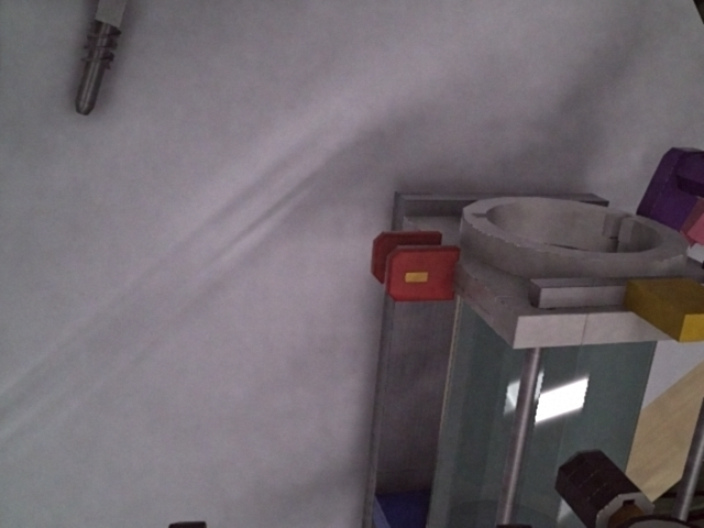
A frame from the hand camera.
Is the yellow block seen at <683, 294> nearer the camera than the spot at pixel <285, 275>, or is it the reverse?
the yellow block seen at <683, 294>

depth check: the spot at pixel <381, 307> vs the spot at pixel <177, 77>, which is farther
the spot at pixel <381, 307>

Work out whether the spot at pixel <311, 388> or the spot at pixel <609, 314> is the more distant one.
the spot at pixel <311, 388>

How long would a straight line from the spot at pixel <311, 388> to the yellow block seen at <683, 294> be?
~20.3 cm

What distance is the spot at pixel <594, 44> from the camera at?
~35.7 cm

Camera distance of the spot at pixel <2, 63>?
~29.2 cm

